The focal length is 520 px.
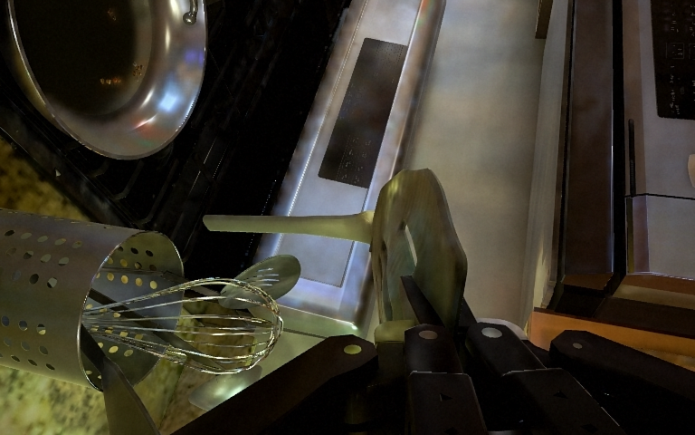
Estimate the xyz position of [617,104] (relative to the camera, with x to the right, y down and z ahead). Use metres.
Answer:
(0.267, -0.112, 0.511)

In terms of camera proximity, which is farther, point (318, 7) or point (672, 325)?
point (318, 7)

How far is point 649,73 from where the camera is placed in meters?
0.492

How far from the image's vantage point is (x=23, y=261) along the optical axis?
0.357m

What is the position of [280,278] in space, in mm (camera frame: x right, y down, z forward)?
(-68, 61, 517)

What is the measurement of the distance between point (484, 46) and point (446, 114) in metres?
0.213

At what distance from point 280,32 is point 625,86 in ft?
2.176

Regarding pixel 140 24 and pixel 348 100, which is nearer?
pixel 140 24

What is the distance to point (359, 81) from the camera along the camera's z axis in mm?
891

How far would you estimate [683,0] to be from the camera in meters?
0.537

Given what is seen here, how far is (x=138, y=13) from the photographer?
1.865ft

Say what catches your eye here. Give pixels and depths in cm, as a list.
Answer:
- stove grate (230, 104): 80.3 cm
- metal whisk (145, 297): 42.4 cm
- slotted spoon (281, 265): 49.1 cm
- slotted spatula (394, 255): 19.8 cm

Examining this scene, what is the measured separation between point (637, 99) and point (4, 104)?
571mm

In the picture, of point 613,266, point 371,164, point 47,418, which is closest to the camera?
point 613,266

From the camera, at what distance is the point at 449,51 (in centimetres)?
113.9

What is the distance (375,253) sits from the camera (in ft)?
0.951

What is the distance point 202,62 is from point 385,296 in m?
0.513

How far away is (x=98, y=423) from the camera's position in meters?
0.636
